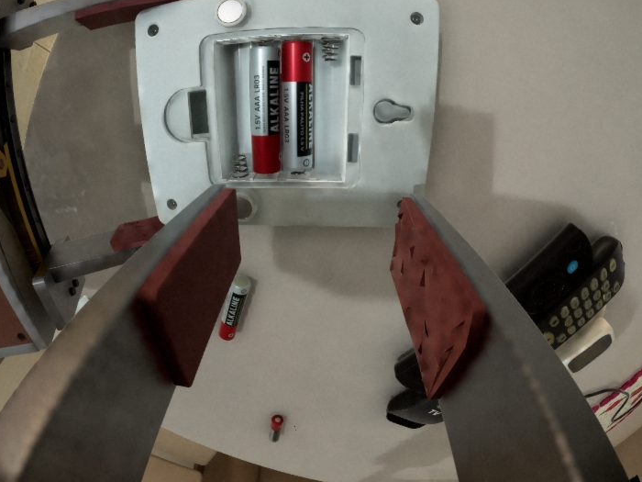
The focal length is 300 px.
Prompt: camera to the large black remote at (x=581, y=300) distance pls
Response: It's roughly 5.5 in from the lens.

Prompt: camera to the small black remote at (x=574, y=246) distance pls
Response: It's roughly 4.8 in from the lens.

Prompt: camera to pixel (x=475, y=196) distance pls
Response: It's roughly 5.1 in from the lens.

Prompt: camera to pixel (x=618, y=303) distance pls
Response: It's roughly 6.8 in from the lens.

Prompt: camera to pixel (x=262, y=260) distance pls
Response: It's roughly 5.8 in from the lens.

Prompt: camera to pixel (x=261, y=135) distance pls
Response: It's roughly 3.7 in from the lens.

